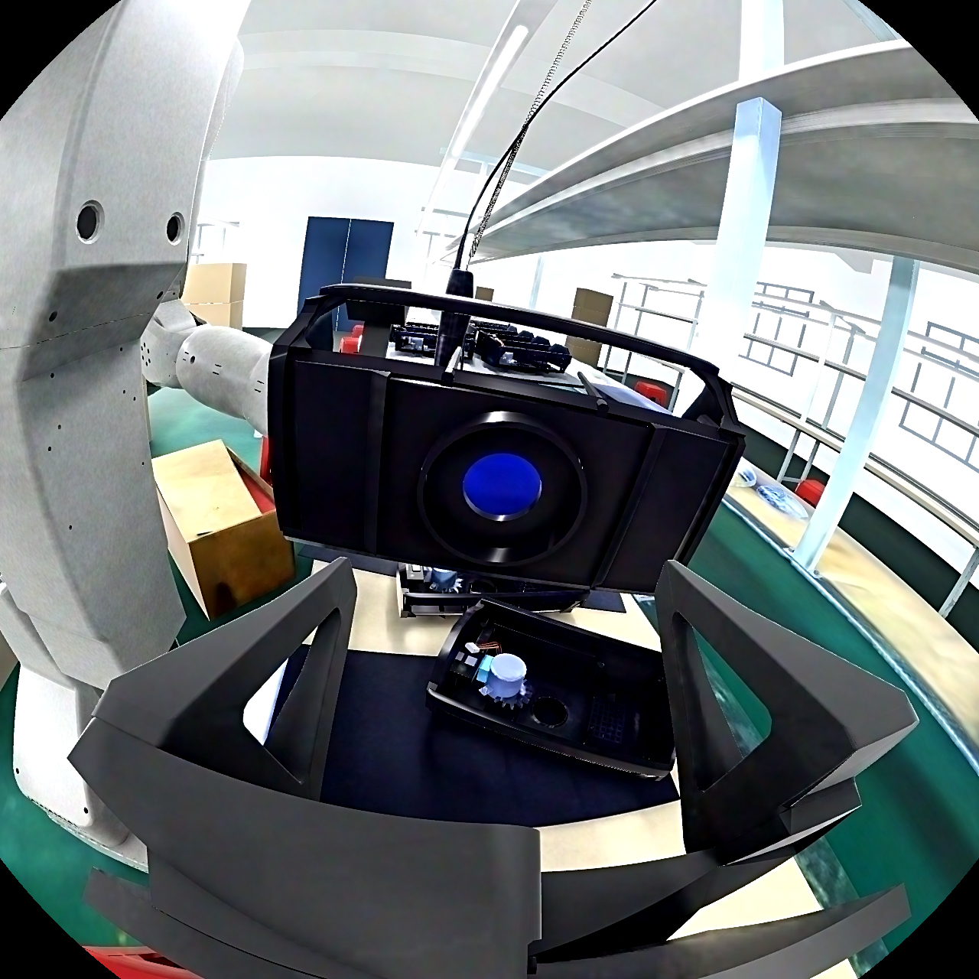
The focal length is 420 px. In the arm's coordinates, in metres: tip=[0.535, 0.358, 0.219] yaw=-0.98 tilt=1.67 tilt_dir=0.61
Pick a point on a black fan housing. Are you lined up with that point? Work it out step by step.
Black fan housing: at (346, 489)
Going straight down, the gripper lands at: (435, 829)
Offset right in the picture ≈ -0.061 m
Offset up in the picture ≈ 0.044 m
Picture right, in the arm's axes = (cos(yaw), sin(yaw)) = (cos(-0.98), sin(-0.98)) = (0.557, -0.830)
Picture up, in the arm's axes = (-sin(yaw), cos(yaw)) = (0.830, 0.557)
Move = offset right · picture right + offset up · picture up = -0.061 · (0.557, -0.830) + 0.044 · (0.830, 0.557) = (0.003, 0.075) m
Goal = tip + move = (0.535, 0.358) + (0.003, 0.075) = (0.538, 0.433) m
Length of the move = √(0.003² + 0.075²) = 0.075 m
Lined up (within 0.02 m)? 0.075 ≥ 0.02, so no
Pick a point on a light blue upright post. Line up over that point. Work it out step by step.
Light blue upright post: at (723, 307)
Going straight down, the gripper lands at: (435, 829)
Offset right in the picture ≈ 0.210 m
Offset up in the picture ≈ 0.325 m
Picture right, in the arm's axes = (cos(yaw), sin(yaw)) = (cos(-0.98), sin(-0.98)) = (0.557, -0.830)
Picture up, in the arm's axes = (-sin(yaw), cos(yaw)) = (0.830, 0.557)
Move = offset right · picture right + offset up · picture up = 0.210 · (0.557, -0.830) + 0.325 · (0.830, 0.557) = (0.387, 0.007) m
Goal = tip + move = (0.535, 0.358) + (0.387, 0.007) = (0.922, 0.365) m
Length of the move = √(0.387² + 0.007²) = 0.387 m
Already lined up (within 0.02 m)? 0.387 ≥ 0.02, so no
